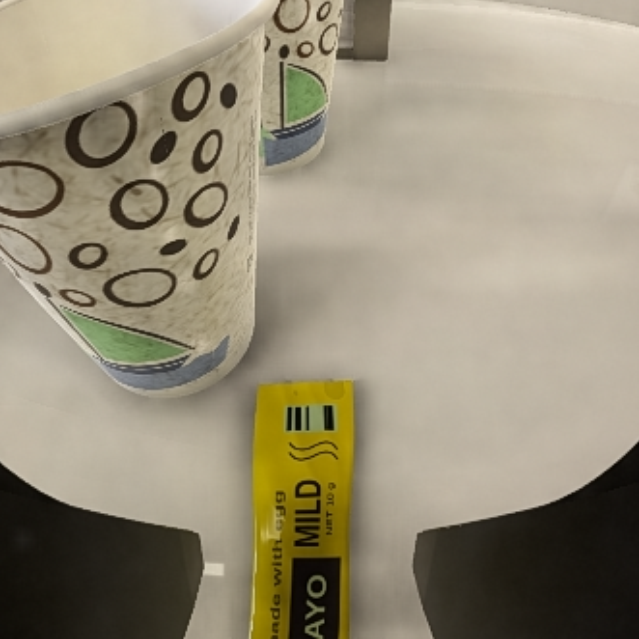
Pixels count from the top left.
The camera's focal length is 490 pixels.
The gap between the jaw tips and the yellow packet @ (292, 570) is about 0.017 m.
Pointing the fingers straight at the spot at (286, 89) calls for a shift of 0.008 m left and 0.120 m up.
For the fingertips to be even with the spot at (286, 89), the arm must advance 0.108 m.
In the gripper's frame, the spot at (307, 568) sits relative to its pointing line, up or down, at 0.015 m down.
